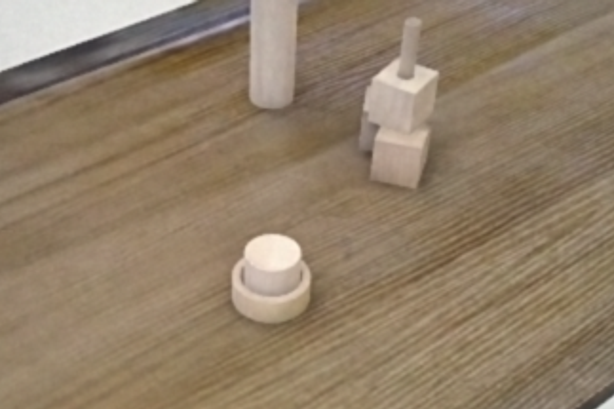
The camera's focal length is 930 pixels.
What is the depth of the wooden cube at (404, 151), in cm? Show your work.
Physical size ≈ 3.2 cm
Edge pixels: (374, 146), (427, 155)
Size in the image = √((427 − 374)² + (155 − 146)²) = 54 px
Depth = focal length × physical size / size in the image = 930 × 3.2 / 54 = 55.1 cm
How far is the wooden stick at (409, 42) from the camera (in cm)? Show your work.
Physical size ≈ 3.6 cm
Edge pixels: (405, 79), (413, 17)
Size in the image = √((413 − 405)² + (79 − 17)²) = 63 px
Depth = focal length × physical size / size in the image = 930 × 3.6 / 63 = 53.1 cm
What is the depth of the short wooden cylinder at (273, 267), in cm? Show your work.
Physical size ≈ 3.3 cm
Edge pixels: (273, 234), (273, 296)
Size in the image = 296 − 234 = 62 px
Depth = focal length × physical size / size in the image = 930 × 3.3 / 62 = 49.5 cm
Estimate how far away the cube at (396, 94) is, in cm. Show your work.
Physical size ≈ 4.1 cm
Edge pixels: (370, 85), (433, 107)
Size in the image = √((433 − 370)² + (107 − 85)²) = 67 px
Depth = focal length × physical size / size in the image = 930 × 4.1 / 67 = 56.9 cm
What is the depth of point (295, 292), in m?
0.473
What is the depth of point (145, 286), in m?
0.501
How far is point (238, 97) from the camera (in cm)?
63.7
